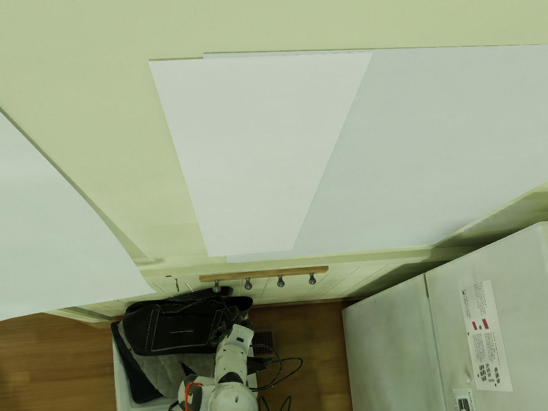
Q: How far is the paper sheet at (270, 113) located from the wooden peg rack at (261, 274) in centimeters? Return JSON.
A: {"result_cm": 84.5}
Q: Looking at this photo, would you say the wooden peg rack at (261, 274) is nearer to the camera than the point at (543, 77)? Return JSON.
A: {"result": false}
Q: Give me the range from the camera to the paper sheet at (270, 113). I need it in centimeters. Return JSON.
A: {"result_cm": 47.3}
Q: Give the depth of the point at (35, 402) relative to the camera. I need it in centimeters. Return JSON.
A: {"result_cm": 224.4}
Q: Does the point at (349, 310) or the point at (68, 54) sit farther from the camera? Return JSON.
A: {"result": "point at (349, 310)"}
